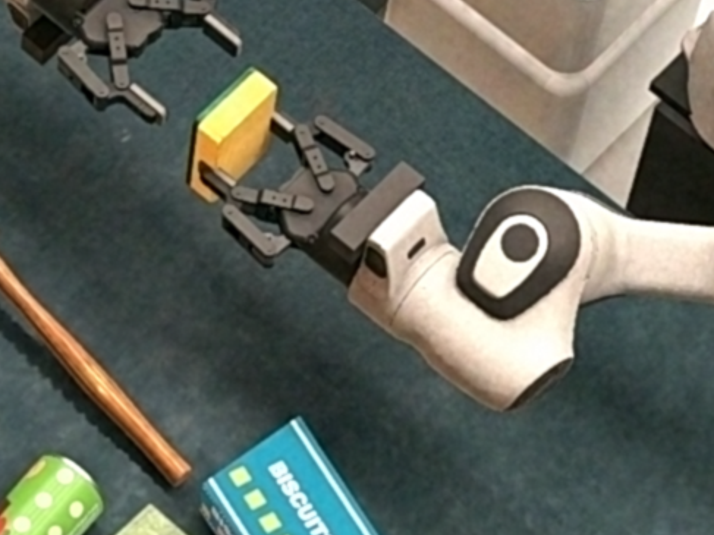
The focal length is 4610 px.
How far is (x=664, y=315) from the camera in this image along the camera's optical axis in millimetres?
4048

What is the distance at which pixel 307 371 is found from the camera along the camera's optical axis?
3992mm

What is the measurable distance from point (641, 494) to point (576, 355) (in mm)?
142

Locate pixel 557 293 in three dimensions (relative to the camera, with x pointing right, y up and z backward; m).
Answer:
(0.163, -0.021, -3.739)

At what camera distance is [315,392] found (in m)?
3.983

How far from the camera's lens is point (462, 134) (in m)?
4.116

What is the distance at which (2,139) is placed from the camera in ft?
13.362

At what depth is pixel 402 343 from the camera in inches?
157.97

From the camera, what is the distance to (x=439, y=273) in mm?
3764

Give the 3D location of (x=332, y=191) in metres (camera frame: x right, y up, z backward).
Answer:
(-0.021, 0.063, -3.825)

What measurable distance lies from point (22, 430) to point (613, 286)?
1.721 feet

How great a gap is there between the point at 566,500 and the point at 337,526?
216 mm

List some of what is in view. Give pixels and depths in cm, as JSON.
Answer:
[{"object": "green chips can", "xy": [74, 497], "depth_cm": 384.5}]

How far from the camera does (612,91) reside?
4.392 metres

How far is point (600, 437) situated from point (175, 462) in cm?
37.3
